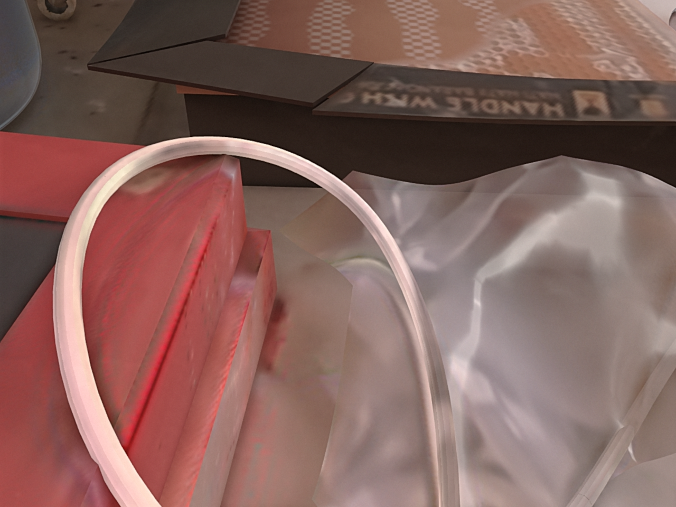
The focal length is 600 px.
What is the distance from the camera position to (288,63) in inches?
14.52

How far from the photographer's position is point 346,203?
29.2 centimetres

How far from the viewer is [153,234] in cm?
22.7

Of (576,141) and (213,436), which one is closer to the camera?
(213,436)

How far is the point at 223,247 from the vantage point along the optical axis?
260mm

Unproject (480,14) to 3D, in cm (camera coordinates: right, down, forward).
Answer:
(11.2, -18.9, 47.1)

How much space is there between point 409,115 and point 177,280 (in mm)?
185

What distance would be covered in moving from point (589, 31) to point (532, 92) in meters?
0.144

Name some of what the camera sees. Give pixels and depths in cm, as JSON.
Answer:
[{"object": "white cable", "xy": [76, 233], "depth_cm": 19.3}]

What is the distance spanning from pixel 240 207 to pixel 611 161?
0.276 meters

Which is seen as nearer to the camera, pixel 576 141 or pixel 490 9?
pixel 576 141

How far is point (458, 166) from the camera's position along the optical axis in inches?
16.55

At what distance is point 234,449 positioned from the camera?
278mm

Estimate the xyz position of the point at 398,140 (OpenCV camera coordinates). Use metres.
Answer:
(0.041, -0.077, 0.406)

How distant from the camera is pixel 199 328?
23.3 cm

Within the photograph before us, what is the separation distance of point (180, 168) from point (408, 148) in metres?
0.194

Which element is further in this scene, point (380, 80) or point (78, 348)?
point (380, 80)

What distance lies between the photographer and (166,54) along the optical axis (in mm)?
371
